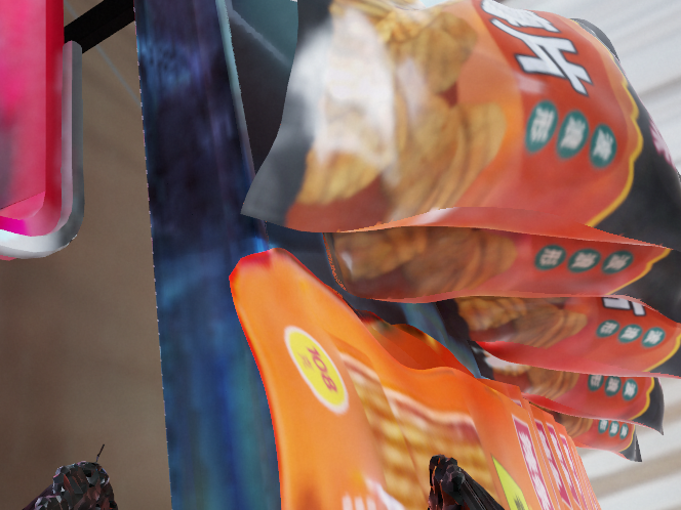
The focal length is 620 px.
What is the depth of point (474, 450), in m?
0.202
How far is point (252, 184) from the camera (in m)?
0.152
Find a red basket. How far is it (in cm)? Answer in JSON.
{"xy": [38, 207], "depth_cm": 26.5}
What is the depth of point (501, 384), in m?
0.283
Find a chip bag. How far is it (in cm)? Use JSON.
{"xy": [390, 67], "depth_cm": 17.0}
